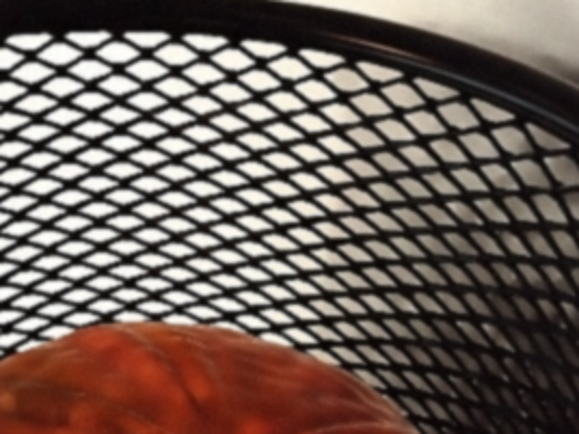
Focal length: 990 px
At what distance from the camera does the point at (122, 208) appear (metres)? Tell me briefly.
0.111 m.

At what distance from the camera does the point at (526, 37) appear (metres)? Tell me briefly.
0.100 m.

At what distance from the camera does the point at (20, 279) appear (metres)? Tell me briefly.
0.297 m.

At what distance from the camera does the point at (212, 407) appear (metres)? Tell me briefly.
0.084 m.

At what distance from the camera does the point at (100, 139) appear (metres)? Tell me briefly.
0.106 m.

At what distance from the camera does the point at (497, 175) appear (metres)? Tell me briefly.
0.106 m.

